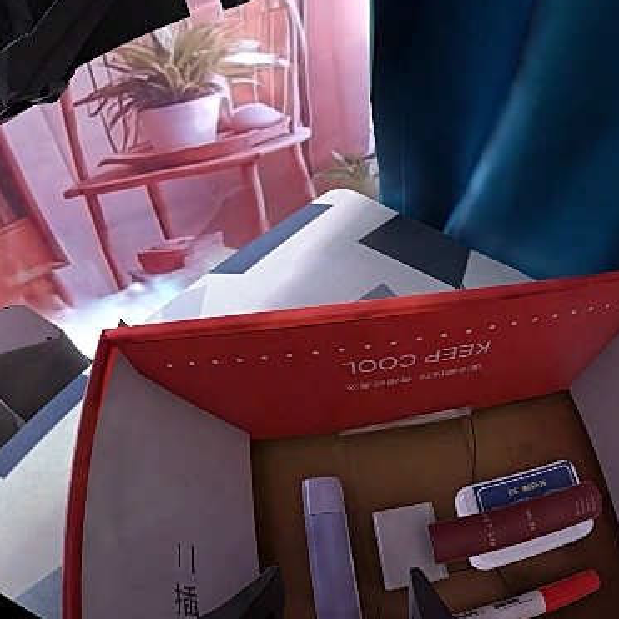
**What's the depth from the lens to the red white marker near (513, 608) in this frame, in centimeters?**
Somewhere near 15.4cm.

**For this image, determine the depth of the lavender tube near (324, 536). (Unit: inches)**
Maybe 7.2in.

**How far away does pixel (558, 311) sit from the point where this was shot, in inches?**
Maybe 6.6in.

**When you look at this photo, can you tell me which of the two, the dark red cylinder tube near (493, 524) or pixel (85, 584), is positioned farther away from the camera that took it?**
The dark red cylinder tube near (493, 524) is the more distant one.

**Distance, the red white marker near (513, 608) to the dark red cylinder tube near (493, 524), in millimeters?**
57mm or so.

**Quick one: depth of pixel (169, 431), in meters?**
0.186m, roughly.

